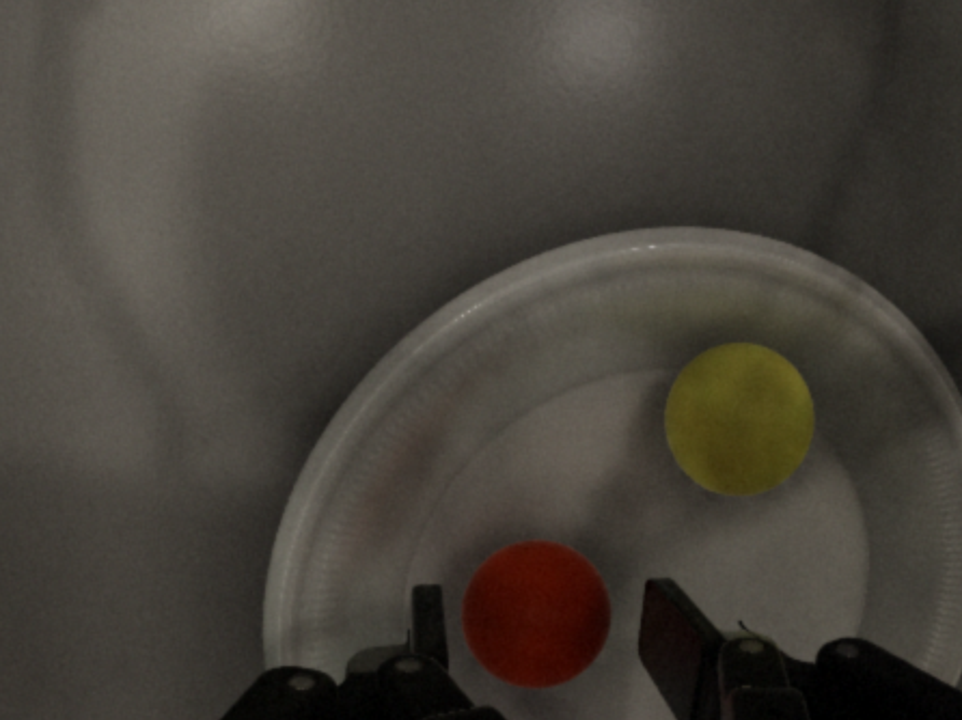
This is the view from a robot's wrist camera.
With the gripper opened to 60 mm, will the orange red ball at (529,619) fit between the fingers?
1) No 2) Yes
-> 2)
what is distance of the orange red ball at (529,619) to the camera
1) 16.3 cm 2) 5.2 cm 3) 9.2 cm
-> 1)
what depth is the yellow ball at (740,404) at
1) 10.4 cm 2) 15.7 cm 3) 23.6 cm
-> 2)
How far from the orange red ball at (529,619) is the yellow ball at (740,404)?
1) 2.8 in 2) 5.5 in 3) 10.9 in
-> 1)
